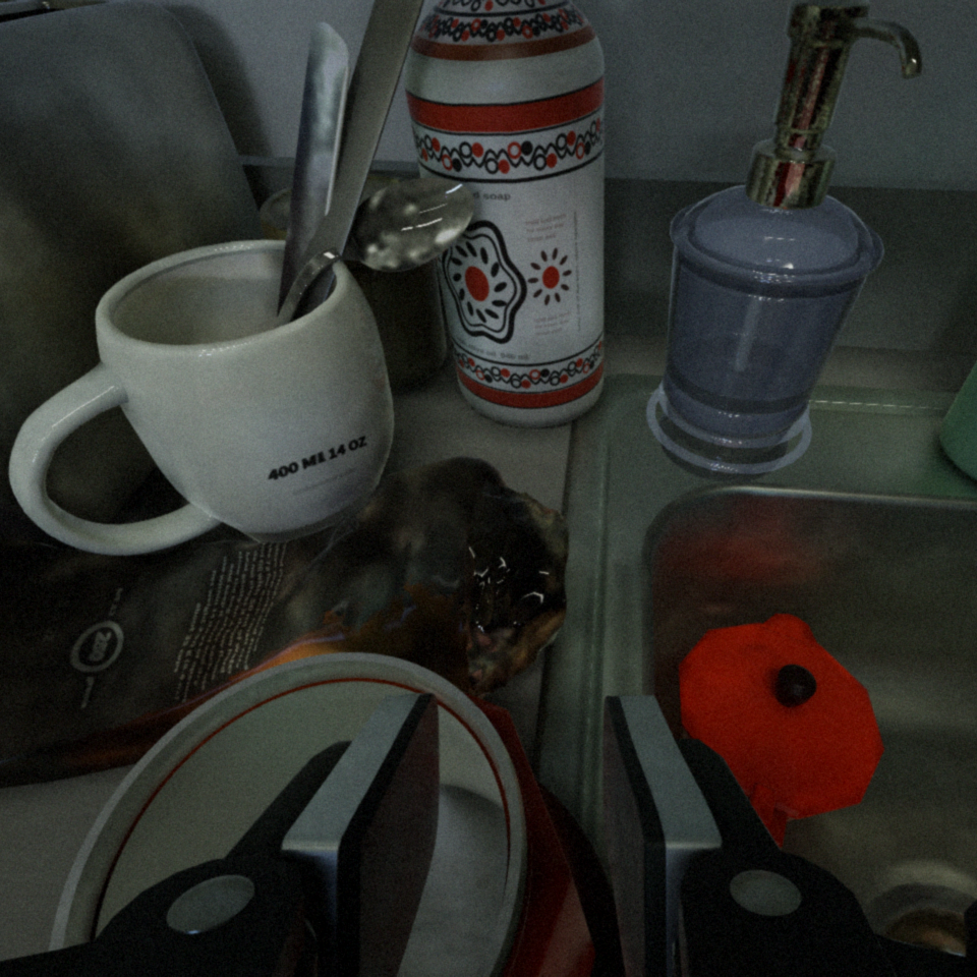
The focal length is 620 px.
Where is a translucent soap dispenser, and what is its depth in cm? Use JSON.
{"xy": [747, 271], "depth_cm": 23.5}
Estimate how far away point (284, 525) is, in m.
0.258
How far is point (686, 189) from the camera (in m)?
0.359
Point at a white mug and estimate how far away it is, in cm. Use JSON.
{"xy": [282, 403], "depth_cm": 21.6}
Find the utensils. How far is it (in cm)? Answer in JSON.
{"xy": [392, 218], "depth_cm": 25.3}
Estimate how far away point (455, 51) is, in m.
0.232
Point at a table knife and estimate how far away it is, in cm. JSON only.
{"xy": [322, 140], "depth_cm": 22.9}
